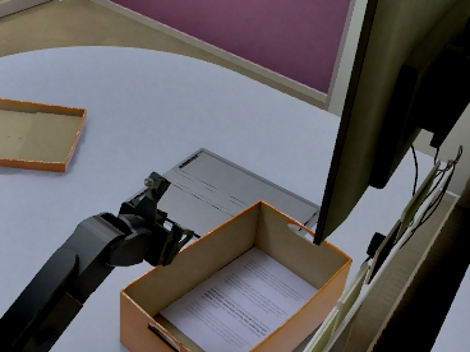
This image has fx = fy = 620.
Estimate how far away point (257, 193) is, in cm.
158.5
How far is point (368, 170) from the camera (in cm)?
109.1
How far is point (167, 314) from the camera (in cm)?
121.6
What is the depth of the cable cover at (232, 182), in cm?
169.0
